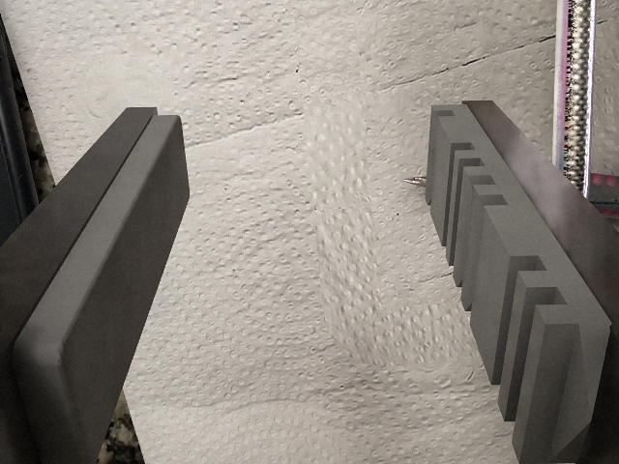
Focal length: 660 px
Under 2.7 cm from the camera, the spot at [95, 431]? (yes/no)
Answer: no
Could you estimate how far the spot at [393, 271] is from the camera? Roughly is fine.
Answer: 18 cm
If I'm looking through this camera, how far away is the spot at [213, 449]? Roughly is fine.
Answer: 19 cm
